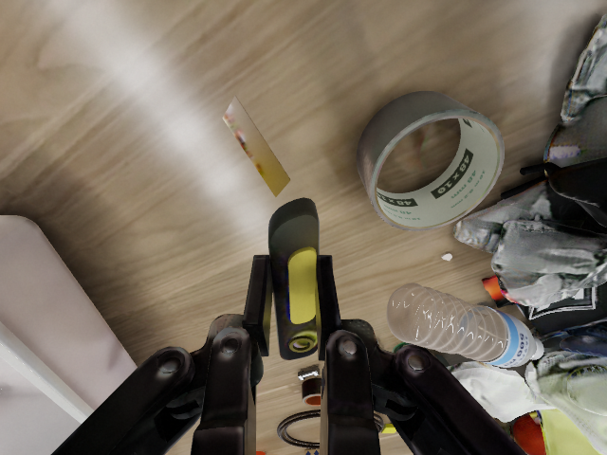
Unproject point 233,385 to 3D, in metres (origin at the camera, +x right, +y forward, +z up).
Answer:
(-0.019, 0.076, -0.043)

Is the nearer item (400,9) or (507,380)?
(400,9)

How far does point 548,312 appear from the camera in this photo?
31.7cm

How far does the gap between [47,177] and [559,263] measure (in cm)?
41.2

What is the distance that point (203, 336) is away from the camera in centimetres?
35.9

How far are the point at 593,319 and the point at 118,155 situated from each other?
1.667 feet

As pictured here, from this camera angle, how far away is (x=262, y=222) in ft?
0.83

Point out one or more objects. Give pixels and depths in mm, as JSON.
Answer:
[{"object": "crumpled silver wrapper", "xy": [532, 249], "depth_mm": 229}, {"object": "coiled dark cable", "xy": [288, 424], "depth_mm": 529}, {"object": "craft knife", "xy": [295, 269], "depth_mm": 119}, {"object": "clear plastic water bottle", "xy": [505, 340], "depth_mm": 292}, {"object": "grey tape roll", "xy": [447, 195], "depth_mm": 214}]

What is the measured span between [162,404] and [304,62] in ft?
0.61

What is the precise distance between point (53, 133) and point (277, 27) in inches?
6.73

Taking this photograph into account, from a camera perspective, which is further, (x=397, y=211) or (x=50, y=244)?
(x=50, y=244)

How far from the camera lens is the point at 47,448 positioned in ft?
1.20

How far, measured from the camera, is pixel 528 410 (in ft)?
1.21

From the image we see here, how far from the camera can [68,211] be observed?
237 millimetres

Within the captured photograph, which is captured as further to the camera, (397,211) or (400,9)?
(397,211)

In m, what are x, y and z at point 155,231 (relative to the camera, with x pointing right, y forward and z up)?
(-0.134, 0.254, -0.004)

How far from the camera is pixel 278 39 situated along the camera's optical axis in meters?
0.17

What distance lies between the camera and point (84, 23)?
0.528 ft
